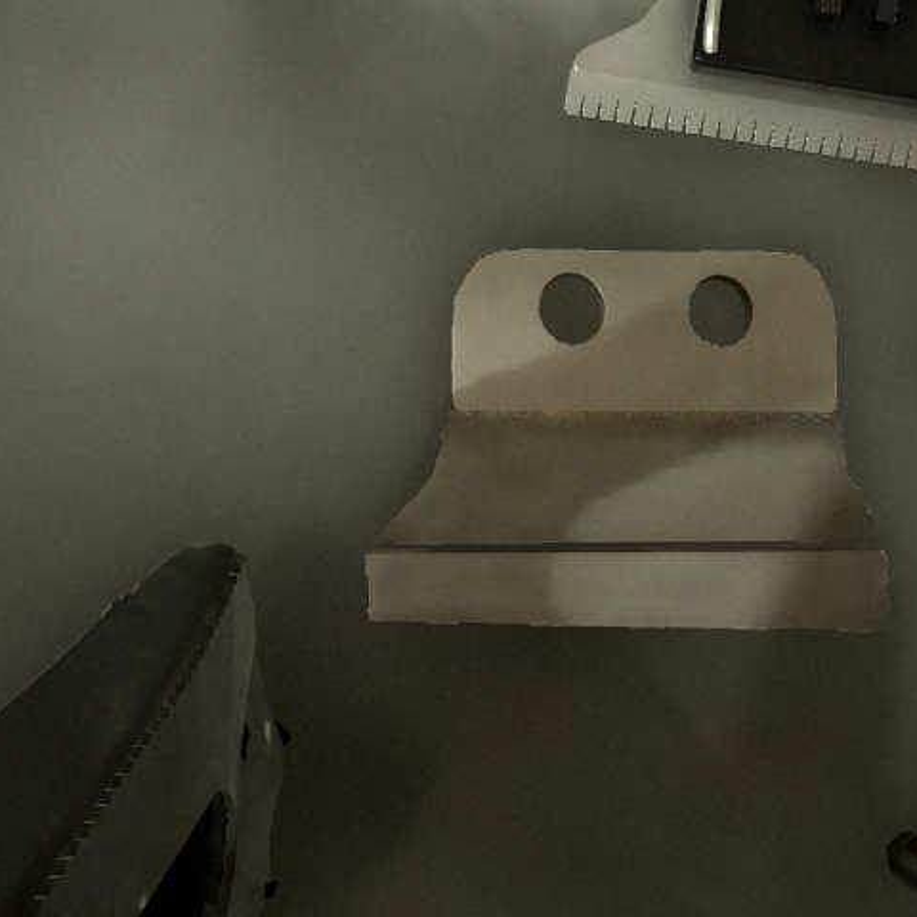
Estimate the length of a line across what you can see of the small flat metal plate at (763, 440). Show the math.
Real span ≈ 2.0 cm
Opposite edges: (625, 250), (626, 542)
Span in the image = √((626 − 625)² + (542 − 250)²) = 292 px
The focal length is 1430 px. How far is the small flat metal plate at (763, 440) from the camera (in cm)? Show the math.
Distance = focal length × real span / span in the image = 1430 × 2.0 / 292 = 9.8 cm
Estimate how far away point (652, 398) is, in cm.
9.9
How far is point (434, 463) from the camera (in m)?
0.100
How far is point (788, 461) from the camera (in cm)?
10.0
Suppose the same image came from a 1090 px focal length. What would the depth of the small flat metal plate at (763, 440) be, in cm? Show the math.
Distance = focal length × real span / span in the image = 1090 × 2.0 / 292 = 7.5 cm
